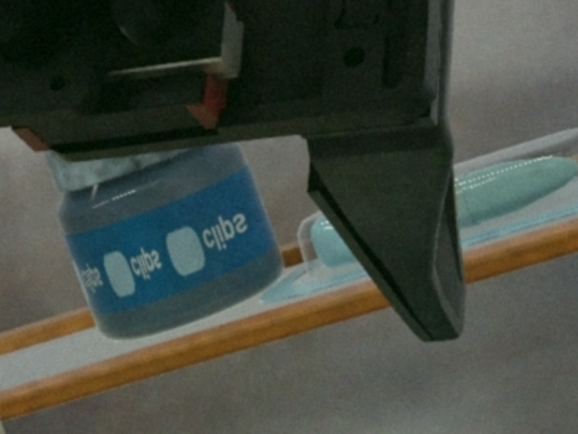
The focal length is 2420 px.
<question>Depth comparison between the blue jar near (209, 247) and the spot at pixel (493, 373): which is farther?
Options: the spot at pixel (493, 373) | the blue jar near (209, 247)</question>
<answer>the spot at pixel (493, 373)</answer>
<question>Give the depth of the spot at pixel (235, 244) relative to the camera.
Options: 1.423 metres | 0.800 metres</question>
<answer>0.800 metres</answer>
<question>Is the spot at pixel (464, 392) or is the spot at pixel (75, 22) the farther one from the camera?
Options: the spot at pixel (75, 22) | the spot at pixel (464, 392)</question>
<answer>the spot at pixel (464, 392)</answer>
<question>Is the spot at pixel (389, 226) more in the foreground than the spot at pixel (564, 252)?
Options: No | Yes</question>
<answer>Yes</answer>
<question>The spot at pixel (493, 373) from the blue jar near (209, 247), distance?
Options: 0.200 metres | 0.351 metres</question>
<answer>0.200 metres</answer>
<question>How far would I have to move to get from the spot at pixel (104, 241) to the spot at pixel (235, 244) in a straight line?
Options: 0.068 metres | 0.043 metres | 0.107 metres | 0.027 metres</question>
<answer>0.043 metres</answer>
